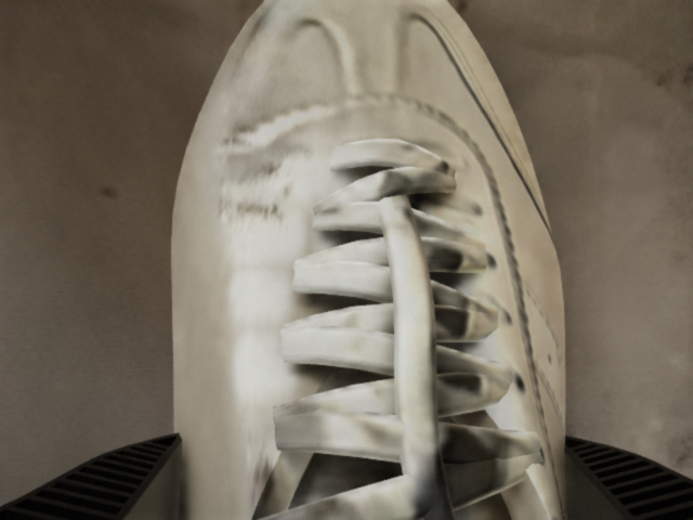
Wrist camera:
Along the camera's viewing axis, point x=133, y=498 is 4.7in out.
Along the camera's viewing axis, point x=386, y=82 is 6.5in out.
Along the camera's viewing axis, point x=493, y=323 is 5.2in out.
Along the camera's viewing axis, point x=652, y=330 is 9.2in out.
